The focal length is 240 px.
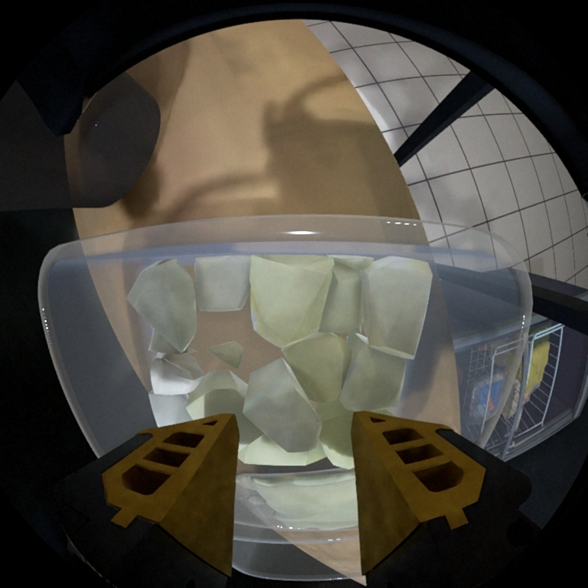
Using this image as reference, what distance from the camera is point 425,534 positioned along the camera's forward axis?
0.070 feet

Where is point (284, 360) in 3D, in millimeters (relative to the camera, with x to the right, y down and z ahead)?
(-5, 32, 113)

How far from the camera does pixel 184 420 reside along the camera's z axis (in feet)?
0.348

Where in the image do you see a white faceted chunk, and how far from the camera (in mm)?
[278,400], 87 mm

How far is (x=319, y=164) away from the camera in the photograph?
0.321ft

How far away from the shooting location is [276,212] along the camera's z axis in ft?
0.341

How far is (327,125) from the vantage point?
9.3 cm

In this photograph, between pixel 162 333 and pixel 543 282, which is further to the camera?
pixel 543 282

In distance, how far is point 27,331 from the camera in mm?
72

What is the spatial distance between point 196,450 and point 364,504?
54mm

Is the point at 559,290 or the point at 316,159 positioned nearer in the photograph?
the point at 316,159

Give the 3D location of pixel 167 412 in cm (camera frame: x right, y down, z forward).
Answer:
(-6.7, 6.2, 10.5)

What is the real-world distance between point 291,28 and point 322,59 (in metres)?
0.035

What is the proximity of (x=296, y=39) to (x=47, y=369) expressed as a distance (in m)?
0.228

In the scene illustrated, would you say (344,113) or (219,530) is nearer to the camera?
(219,530)

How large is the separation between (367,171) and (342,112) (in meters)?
0.033

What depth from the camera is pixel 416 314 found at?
7.9 centimetres

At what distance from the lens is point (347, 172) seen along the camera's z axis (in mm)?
98
